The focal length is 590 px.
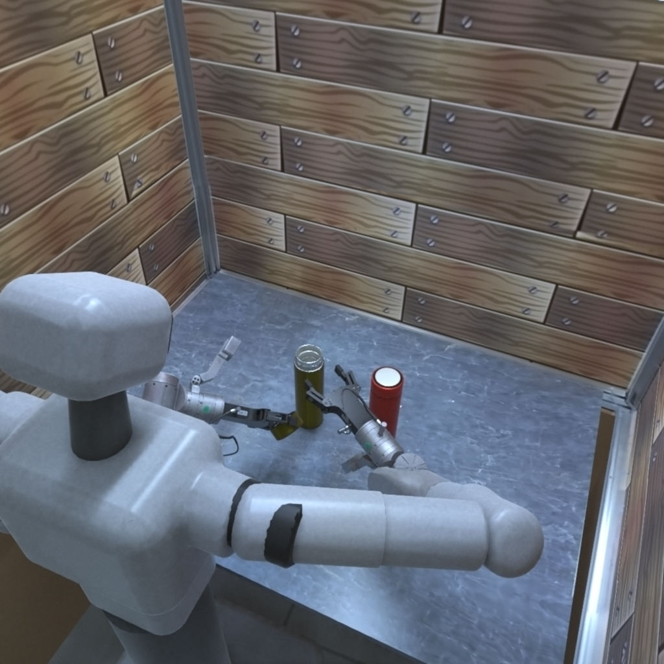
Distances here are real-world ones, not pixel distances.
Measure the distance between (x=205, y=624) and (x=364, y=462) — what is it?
0.397 meters

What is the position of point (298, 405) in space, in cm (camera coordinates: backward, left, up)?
(-132.3, 7.5, -16.6)

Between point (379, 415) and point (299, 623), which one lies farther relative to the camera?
point (299, 623)

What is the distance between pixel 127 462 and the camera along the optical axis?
0.698 meters

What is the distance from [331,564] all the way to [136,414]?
12.09 inches

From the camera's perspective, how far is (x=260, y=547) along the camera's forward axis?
0.667 metres

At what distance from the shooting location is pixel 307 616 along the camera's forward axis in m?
1.769

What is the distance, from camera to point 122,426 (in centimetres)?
70.3

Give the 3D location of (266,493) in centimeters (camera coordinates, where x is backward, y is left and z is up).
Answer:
(-69.0, 7.8, -19.0)

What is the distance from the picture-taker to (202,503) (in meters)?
0.687

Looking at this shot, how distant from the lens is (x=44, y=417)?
0.745 meters

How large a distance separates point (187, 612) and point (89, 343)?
53.3cm

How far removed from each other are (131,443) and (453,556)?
410 millimetres

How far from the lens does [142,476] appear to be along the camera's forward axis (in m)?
0.684

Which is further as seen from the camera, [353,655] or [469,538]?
[353,655]

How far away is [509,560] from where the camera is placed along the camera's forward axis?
0.702 m
